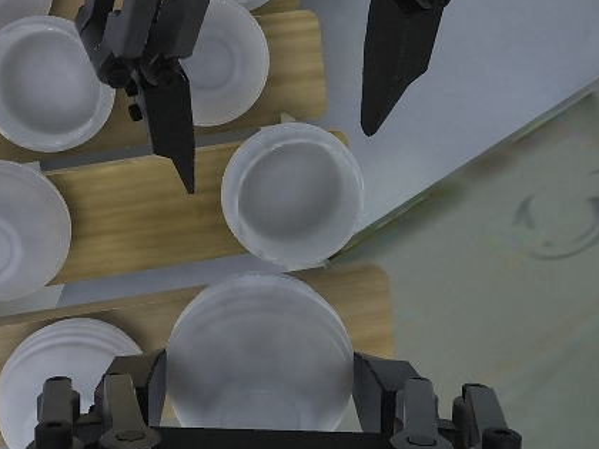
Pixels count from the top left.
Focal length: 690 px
Looking through the camera, point column 270, row 341 is about one hundred ninety-five millimetres away.
The camera sees point column 397, row 63 at a depth of two hundred twenty-five millimetres.
The range from the camera to point column 134, row 103 is two hundred nine millimetres.
The distance from the camera to point column 435, row 164 comes out to four hundred eighty-nine millimetres.
Of point column 298, row 334 and point column 221, row 248, the shallower in depth is point column 298, row 334.
The distance from the camera to point column 159, row 33 is one hundred seventy-five millimetres.
